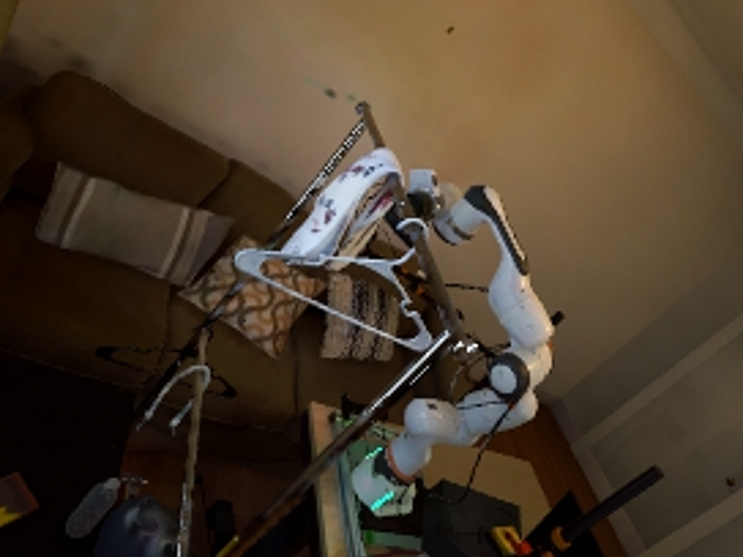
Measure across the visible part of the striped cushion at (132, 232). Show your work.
Physical span ≈ 27.1 cm
Opposite edges: (122, 264), (144, 197)
Span in pixels = √((144 - 122)² + (264 - 197)²) = 71 px
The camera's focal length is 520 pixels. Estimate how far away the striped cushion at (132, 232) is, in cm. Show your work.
Distance from the camera = focal length × physical span / span in pixels = 520 × 27.1 / 71 = 198.5 cm
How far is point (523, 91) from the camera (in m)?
2.78
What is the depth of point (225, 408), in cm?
190.7
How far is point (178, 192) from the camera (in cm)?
212.8
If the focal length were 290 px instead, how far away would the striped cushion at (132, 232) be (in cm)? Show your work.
Distance from the camera = focal length × physical span / span in pixels = 290 × 27.1 / 71 = 110.7 cm
